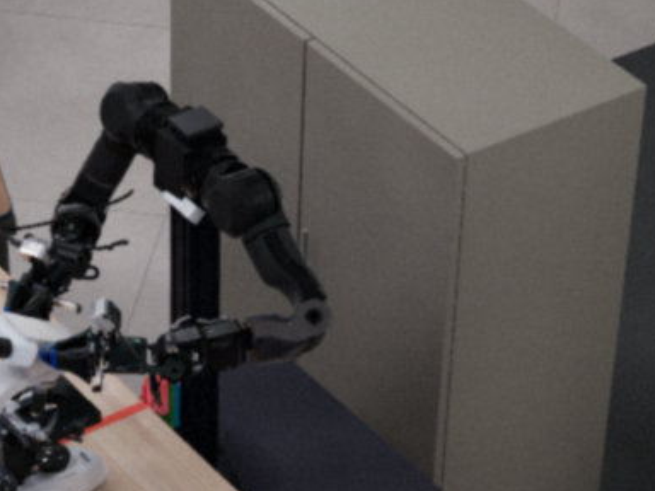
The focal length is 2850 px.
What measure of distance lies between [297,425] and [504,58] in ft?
2.46

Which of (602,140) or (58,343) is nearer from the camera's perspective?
(58,343)

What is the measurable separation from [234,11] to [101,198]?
72.8cm

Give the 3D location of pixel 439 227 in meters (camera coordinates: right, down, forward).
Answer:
(0.194, -0.031, 4.958)

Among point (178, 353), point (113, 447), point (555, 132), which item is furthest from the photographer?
point (555, 132)

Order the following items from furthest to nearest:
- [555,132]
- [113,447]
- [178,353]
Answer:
[555,132] > [113,447] > [178,353]

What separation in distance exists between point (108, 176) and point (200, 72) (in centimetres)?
88.4

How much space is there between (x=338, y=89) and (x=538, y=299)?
1.726ft

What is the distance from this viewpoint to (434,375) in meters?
5.14

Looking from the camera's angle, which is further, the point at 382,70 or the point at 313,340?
the point at 382,70

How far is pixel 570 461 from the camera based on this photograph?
17.987 ft

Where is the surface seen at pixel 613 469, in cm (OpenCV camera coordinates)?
(57.9, 45.5, 580.5)

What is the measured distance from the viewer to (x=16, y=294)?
4.42 m

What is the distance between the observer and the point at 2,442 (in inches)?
172.64

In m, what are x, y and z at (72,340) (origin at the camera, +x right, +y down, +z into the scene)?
(-0.386, 0.143, 4.305)

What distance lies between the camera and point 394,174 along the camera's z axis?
197.78 inches

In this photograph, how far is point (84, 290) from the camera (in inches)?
245.76

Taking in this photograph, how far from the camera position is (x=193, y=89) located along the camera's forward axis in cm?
554.2

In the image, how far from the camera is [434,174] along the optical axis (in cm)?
491.6

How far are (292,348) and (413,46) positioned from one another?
0.97 metres

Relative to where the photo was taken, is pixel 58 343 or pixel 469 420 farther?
pixel 469 420

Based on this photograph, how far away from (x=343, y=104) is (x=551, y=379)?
67.0 centimetres

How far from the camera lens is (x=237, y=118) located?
5431 mm
